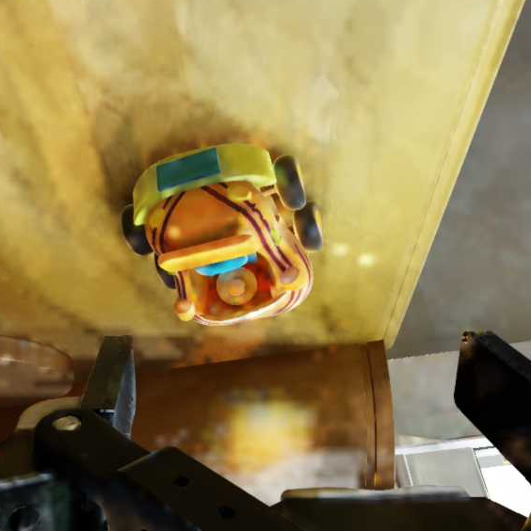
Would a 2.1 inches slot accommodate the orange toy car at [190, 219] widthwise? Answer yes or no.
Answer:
No.
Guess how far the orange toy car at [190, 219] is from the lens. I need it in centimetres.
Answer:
The orange toy car at [190, 219] sits about 28.1 centimetres away.
